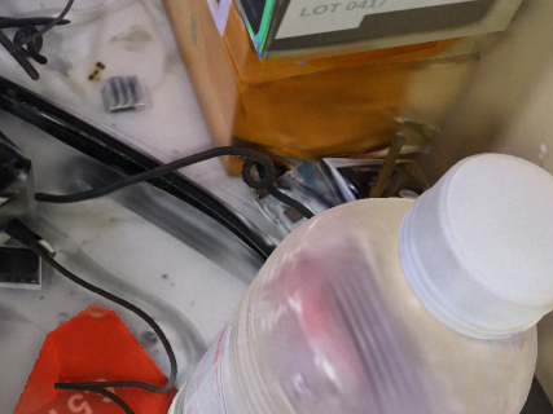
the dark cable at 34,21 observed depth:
383 mm
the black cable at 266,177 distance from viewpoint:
328 mm
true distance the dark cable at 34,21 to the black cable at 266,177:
151 mm
